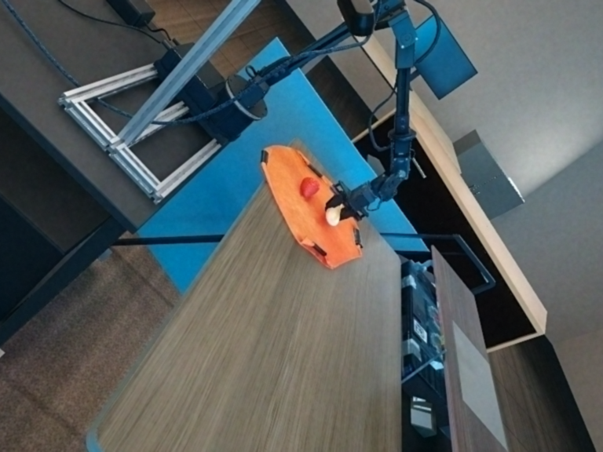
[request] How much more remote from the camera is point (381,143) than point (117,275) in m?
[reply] 0.92
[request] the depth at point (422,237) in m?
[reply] 1.11
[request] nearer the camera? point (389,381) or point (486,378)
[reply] point (389,381)
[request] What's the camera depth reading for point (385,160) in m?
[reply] 2.22
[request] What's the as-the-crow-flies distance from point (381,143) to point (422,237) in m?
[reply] 1.22
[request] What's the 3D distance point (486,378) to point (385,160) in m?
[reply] 1.49
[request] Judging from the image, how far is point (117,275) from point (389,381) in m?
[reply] 0.95
